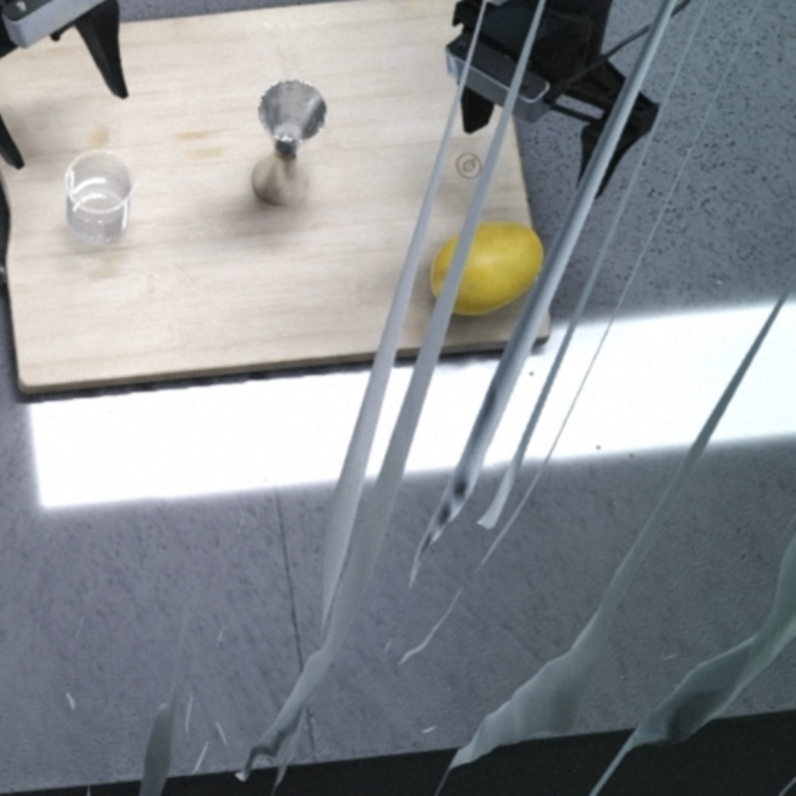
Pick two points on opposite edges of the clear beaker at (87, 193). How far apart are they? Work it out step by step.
Real size ≈ 4.6 cm
Edge pixels: (65, 186), (128, 206)
Size in the image = √((128 - 65)² + (206 - 186)²) = 66 px
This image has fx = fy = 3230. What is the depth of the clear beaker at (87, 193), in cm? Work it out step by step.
Depth = focal length × real size / size in the image = 3230 × 4.6 / 66 = 225.1 cm
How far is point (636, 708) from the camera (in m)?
2.184
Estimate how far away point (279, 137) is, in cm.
225.2
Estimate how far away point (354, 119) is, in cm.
232.3
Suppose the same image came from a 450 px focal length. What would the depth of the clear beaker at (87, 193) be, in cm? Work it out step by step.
Depth = focal length × real size / size in the image = 450 × 4.6 / 66 = 31.4 cm
